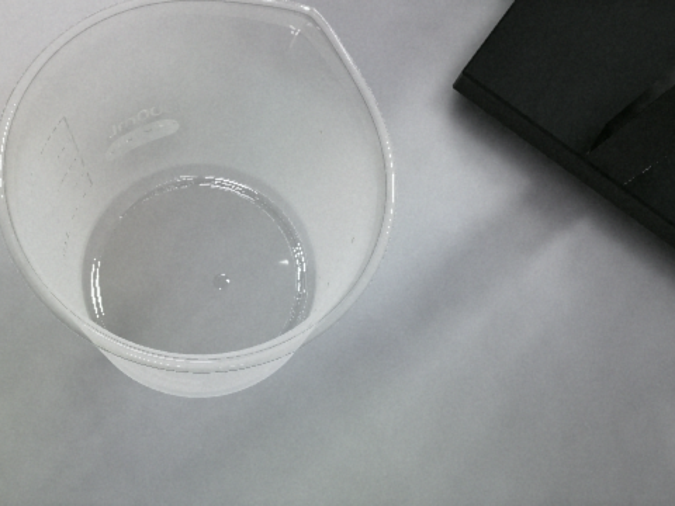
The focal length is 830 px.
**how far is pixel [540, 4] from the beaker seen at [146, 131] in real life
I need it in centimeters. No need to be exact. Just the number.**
15

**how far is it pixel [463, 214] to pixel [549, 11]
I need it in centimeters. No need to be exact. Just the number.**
8

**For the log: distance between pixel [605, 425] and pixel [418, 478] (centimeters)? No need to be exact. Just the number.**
7

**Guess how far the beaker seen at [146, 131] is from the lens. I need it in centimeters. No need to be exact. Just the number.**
23

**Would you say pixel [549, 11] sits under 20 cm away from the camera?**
no

